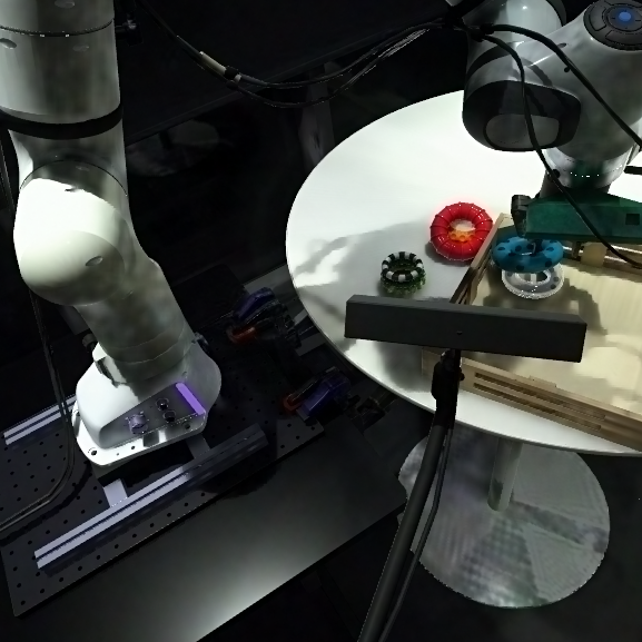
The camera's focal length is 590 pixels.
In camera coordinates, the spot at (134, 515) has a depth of seventy-seven centimetres.
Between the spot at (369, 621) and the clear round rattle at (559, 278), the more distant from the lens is the clear round rattle at (559, 278).
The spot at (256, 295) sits ninety-nine centimetres from the camera.
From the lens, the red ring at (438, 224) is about ninety-one centimetres away.
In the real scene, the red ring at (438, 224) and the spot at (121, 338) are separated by fifty centimetres, point to point.
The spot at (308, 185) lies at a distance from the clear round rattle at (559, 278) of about forty-nine centimetres.
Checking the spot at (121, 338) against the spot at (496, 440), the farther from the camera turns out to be the spot at (496, 440).
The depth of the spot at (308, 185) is one hundred eleven centimetres.
